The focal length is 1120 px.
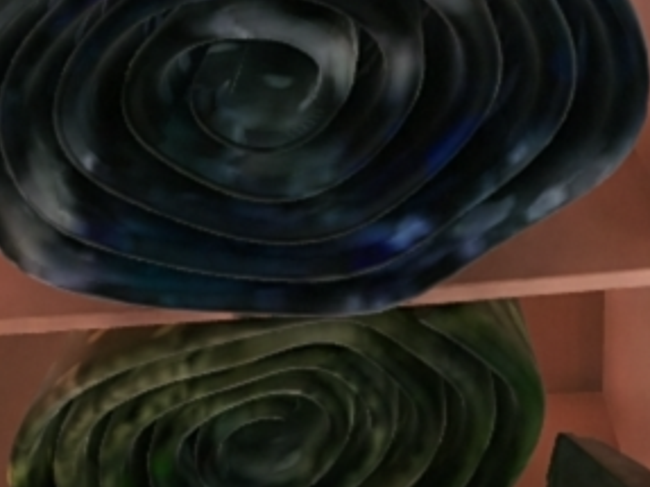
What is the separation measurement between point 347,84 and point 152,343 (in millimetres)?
47

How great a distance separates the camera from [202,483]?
175 mm

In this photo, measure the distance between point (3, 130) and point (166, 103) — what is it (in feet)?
0.069

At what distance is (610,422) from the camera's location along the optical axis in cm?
22.1

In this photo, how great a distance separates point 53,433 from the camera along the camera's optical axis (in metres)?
0.182

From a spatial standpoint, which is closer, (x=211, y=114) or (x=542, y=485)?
(x=211, y=114)

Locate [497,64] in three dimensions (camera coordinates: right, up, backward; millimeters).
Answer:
(19, 20, -130)

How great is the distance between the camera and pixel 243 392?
16.7 centimetres

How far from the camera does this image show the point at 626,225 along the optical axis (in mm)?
158

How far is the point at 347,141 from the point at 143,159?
0.027m

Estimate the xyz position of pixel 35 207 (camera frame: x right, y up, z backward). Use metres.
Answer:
(-0.035, 0.004, -0.134)

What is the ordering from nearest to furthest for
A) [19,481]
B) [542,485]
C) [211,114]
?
[211,114], [19,481], [542,485]

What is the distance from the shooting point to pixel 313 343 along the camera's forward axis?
6.55 inches

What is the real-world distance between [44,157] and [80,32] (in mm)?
27

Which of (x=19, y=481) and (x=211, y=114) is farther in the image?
(x=19, y=481)

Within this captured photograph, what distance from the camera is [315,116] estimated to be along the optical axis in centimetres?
13.3

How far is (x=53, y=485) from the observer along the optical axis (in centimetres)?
18.0

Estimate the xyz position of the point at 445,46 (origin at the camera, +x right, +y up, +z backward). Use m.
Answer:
(0.015, 0.026, -0.148)

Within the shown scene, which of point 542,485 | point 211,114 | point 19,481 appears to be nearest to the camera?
point 211,114

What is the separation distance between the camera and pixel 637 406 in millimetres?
194

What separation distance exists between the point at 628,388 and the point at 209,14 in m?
0.109

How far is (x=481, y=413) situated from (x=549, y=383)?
68mm
